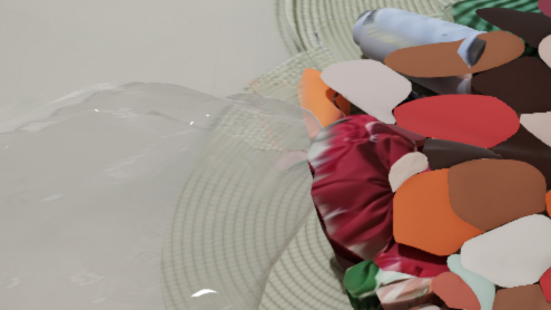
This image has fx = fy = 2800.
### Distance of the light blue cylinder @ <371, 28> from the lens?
2.1 metres

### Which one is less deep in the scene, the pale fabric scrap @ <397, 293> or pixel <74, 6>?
The pale fabric scrap @ <397, 293>

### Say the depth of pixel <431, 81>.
2.1 metres

